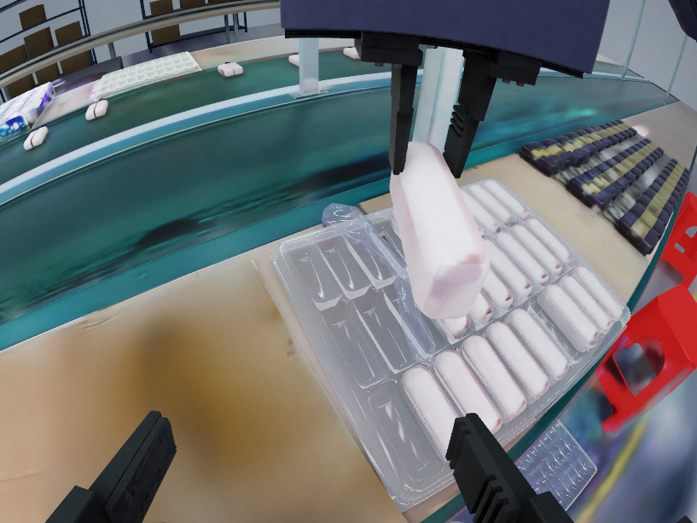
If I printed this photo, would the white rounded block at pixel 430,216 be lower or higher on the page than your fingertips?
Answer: In the photo, the white rounded block at pixel 430,216 appears higher than the fingertips.
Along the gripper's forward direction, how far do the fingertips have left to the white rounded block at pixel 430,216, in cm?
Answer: Something like 7.1 cm.
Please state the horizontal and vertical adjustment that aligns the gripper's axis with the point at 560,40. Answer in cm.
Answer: In the tool frame, pointing the fingers straight at the point at 560,40 calls for a shift of 10.7 cm to the right and 14.0 cm up.
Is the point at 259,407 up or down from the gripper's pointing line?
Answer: In the gripper frame, the vertical direction toward the point at 259,407 is down.
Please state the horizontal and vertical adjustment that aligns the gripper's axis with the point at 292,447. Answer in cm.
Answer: Move 2.5 cm to the left and 18.0 cm down.
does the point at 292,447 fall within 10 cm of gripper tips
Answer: nope
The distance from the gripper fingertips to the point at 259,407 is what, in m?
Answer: 0.278 m in a straight line.
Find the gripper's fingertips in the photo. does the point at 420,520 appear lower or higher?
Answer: In the photo, the point at 420,520 appears lower than the gripper's fingertips.
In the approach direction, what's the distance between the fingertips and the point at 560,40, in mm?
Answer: About 44 mm.
